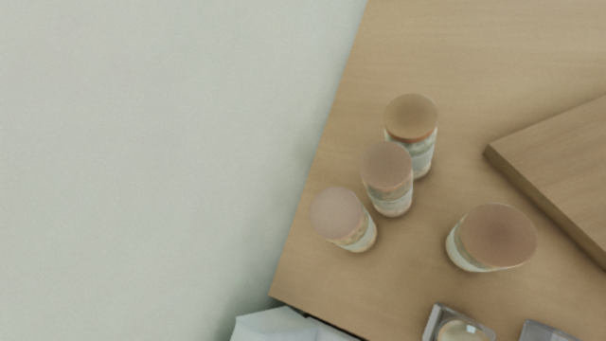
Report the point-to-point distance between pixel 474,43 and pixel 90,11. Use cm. In the real scene, pixel 474,43 and pixel 90,11 are separated by 42.3 centimetres, point to point.
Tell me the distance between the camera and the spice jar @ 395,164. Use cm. The spice jar @ 395,164 appears at a camera distance of 23.5 centimetres.
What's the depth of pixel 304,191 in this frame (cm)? By my estimate, pixel 304,191 is 38.4 centimetres from the camera.
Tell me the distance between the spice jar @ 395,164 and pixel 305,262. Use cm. The vector from the spice jar @ 395,164 to pixel 305,262 has a length of 18.3 centimetres.
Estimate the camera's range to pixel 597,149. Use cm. In camera coordinates, pixel 597,149 has a depth of 26.4 centimetres.
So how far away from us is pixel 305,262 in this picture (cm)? Pixel 305,262 has a depth from the camera of 35.0 centimetres.
